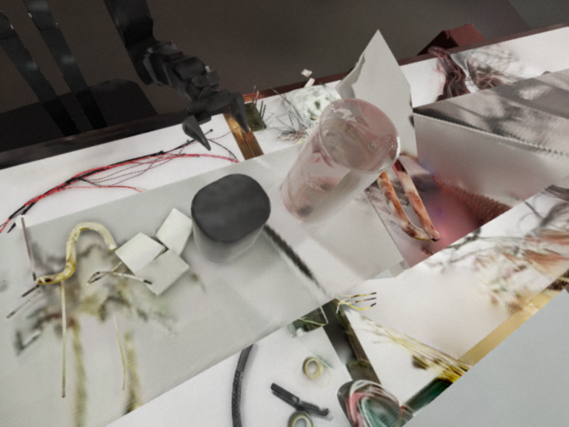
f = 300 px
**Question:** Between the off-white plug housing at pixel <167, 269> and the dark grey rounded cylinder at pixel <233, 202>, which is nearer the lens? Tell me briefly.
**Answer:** The dark grey rounded cylinder.

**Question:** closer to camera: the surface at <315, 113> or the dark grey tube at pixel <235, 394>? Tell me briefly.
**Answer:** It looks like the dark grey tube at pixel <235, 394> is nearer.

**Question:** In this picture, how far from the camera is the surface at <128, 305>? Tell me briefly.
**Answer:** Looks like 34.2cm.

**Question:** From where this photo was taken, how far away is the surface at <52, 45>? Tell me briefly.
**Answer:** The surface at <52, 45> sits about 80.4cm away.

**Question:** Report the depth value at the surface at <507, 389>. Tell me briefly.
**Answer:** Somewhere near 162.5cm.

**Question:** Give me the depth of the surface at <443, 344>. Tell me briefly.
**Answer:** Roughly 81.1cm from the viewpoint.

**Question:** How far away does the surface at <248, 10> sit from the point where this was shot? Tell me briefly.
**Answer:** The camera is 212.7cm from the surface at <248, 10>.

